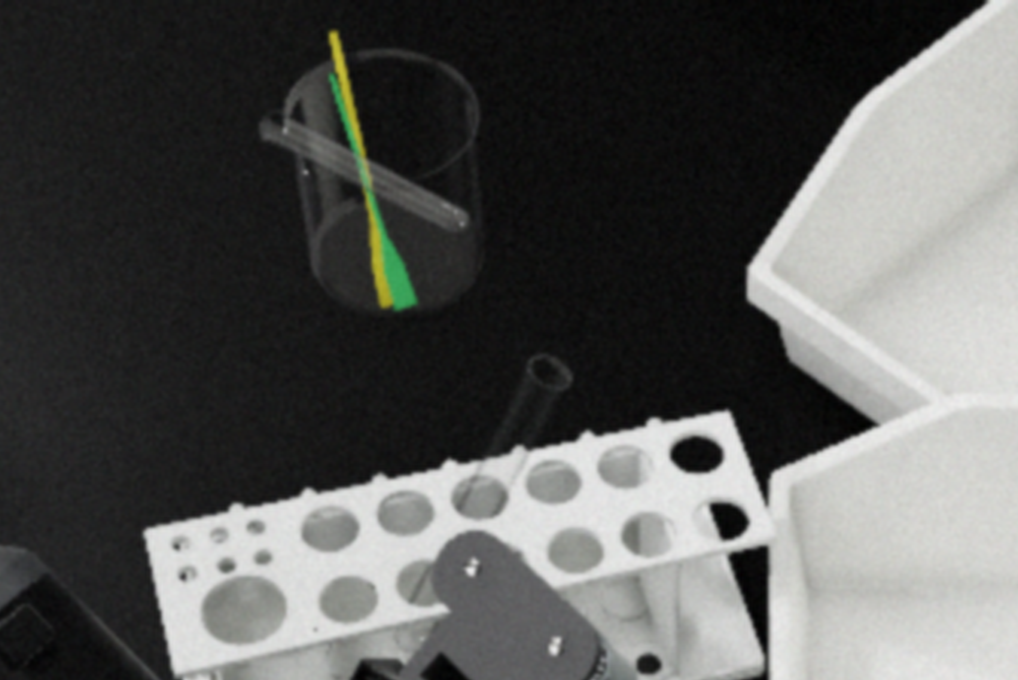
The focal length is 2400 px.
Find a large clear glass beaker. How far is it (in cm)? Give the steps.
Position in the image: (434, 135)
Edges: (381, 49), (394, 316)
Span in the image = sqrt((394 - 381)**2 + (316 - 49)**2) = 267 px
Physical span ~ 12.1 cm
Distance = focal length * physical span / span in the image = 2400 * 12.1 / 267 = 108.8 cm
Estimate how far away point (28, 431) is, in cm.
107.6
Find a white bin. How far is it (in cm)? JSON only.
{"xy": [1004, 150], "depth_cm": 118.5}
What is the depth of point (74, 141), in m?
1.176
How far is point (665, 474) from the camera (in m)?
0.964
